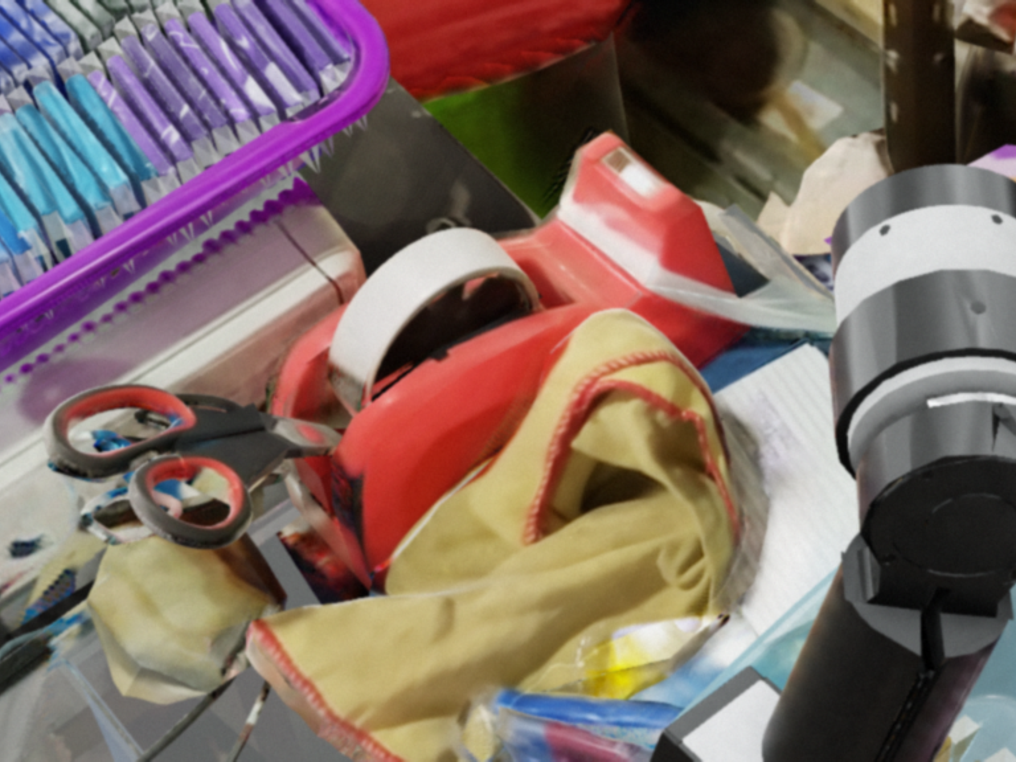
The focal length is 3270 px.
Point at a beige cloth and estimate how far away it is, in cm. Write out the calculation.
Position in the image: (617, 574)
Edge pixels: (345, 755), (720, 414)
Size in the image = sqrt((720 - 345)**2 + (755 - 414)**2) = 507 px
True size ~ 20.4 cm
Distance = focal length * true size / size in the image = 3270 * 20.4 / 507 = 131.6 cm
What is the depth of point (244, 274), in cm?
135.7
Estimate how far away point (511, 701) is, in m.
1.313
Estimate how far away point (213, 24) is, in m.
1.394
